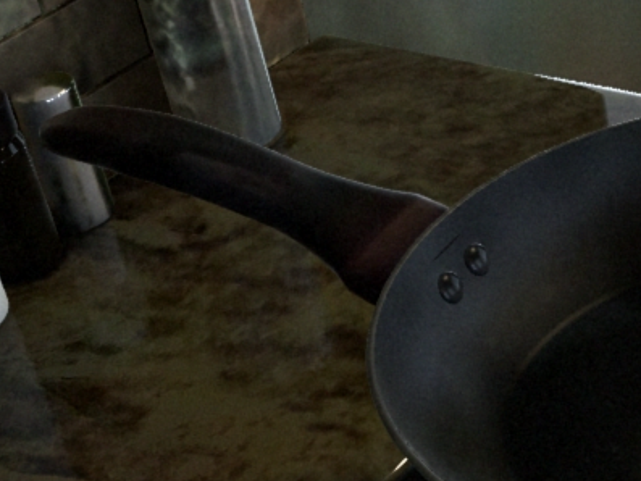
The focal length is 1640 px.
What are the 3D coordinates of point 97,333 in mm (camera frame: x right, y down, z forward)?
(-99, 41, 728)

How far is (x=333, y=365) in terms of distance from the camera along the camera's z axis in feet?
2.20

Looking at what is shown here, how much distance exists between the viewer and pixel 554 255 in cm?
48.7

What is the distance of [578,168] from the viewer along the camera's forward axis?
49.2cm

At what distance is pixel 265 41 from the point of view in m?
0.93

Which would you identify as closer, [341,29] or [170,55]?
[170,55]

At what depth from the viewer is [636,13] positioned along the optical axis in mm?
1228

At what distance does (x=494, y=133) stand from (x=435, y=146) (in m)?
0.03

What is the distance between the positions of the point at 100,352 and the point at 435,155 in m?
0.20

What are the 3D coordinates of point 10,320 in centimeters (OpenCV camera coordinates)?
(-14.2, 3.7, 75.3)

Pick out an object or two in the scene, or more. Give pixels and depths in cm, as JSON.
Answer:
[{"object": "frying pan", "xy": [543, 368], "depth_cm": 46.4}]

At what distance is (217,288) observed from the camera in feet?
2.42

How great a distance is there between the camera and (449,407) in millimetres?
440

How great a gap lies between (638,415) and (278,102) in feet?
1.55

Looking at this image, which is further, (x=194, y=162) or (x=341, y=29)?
(x=341, y=29)

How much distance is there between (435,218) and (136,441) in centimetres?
22.4

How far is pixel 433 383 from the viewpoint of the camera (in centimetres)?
44.3

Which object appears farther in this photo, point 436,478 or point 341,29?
point 341,29
